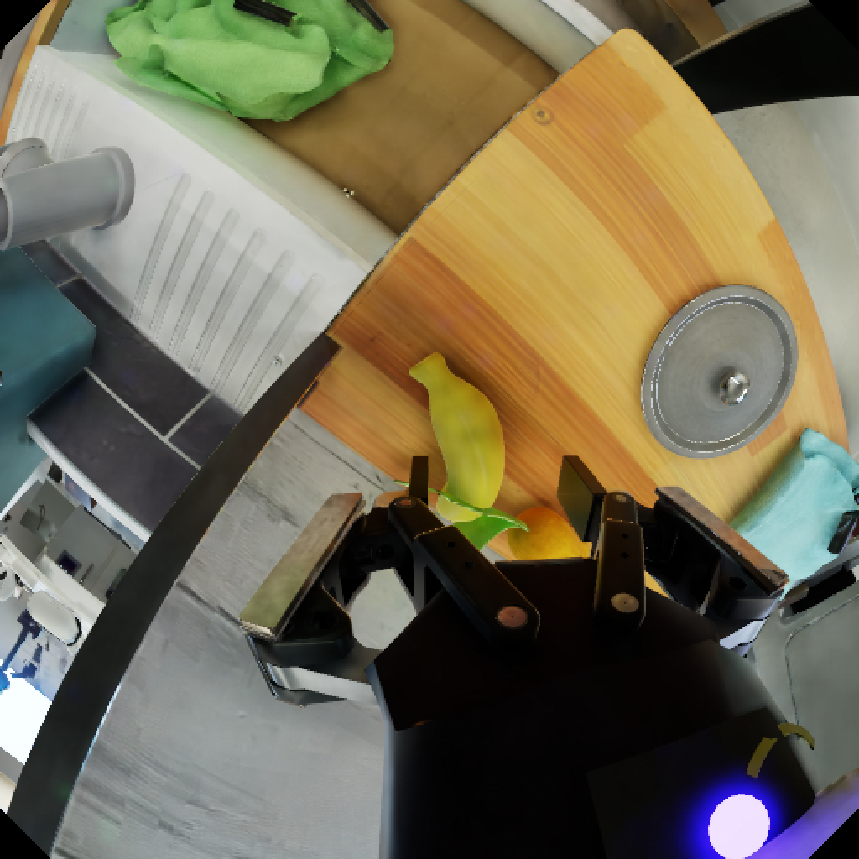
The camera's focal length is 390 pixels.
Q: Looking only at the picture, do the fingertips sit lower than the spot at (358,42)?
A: yes
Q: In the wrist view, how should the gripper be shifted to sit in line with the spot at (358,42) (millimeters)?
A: left: 70 millimeters, up: 234 millimeters
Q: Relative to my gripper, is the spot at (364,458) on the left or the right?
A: left
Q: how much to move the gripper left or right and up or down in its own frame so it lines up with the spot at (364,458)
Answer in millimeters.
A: left: 65 millimeters, down: 16 millimeters
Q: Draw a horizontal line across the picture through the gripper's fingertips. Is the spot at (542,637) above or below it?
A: below
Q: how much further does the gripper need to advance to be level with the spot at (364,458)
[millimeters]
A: 46 millimeters
